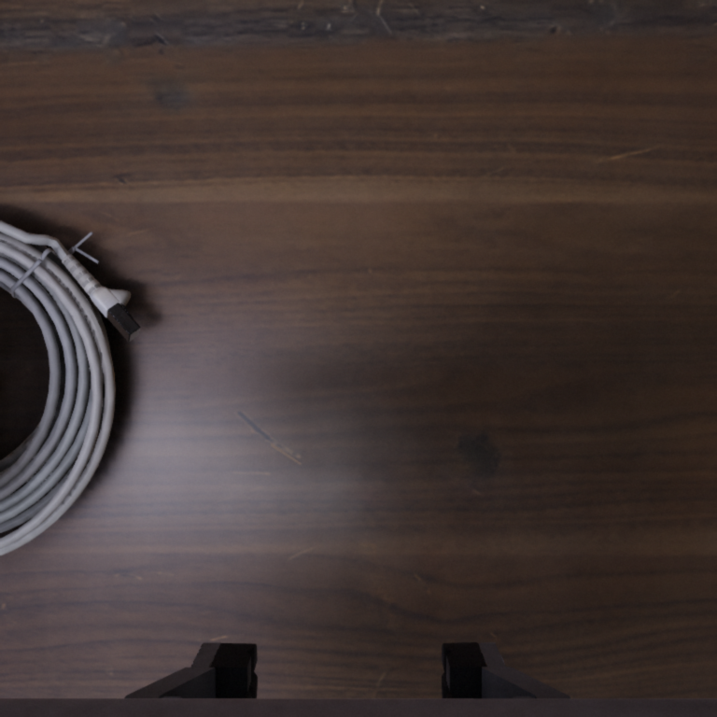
<question>In this photo, does the white ethernet cable @ (68, 411) lie less than 20cm from the point the shot was taken from? Yes or no?</question>
<answer>No.</answer>
<question>In the actual world, point (368, 180) is how far from the white ethernet cable @ (68, 411), in cm? Round it. Leave out the unit.</question>
<answer>18</answer>
<question>How far are point (538, 213) and point (85, 316) from each other, in cm? Round it. Leave out the unit.</question>
<answer>22</answer>
<question>Where along the depth axis is point (368, 180), counting from the camera, in cm? Round it. Leave out the unit.</question>
<answer>35</answer>
